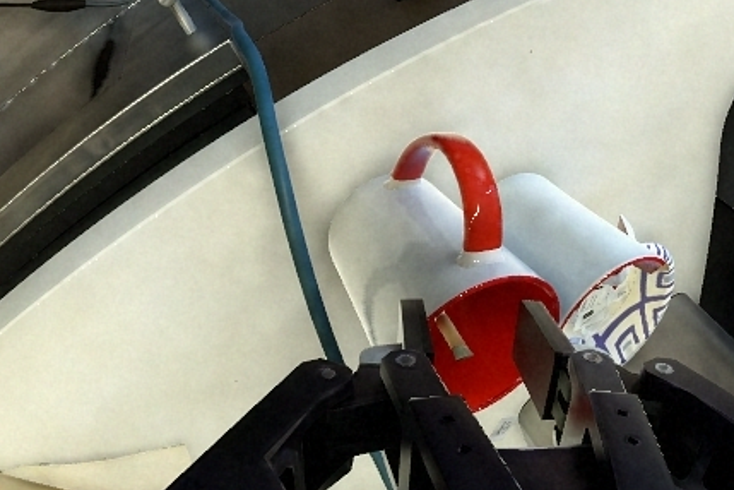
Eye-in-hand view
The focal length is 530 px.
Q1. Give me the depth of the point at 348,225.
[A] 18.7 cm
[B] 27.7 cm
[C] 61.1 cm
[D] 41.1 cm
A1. [B]

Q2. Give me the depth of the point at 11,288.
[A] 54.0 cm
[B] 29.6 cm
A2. [B]

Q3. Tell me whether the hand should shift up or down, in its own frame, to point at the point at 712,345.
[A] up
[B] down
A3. [B]

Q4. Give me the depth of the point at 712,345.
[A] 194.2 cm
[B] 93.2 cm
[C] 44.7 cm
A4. [C]

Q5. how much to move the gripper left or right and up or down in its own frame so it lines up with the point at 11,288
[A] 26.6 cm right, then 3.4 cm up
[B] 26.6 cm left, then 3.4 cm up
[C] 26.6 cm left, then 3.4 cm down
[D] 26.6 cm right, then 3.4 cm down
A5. [C]

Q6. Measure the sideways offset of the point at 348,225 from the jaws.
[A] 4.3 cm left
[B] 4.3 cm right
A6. [A]

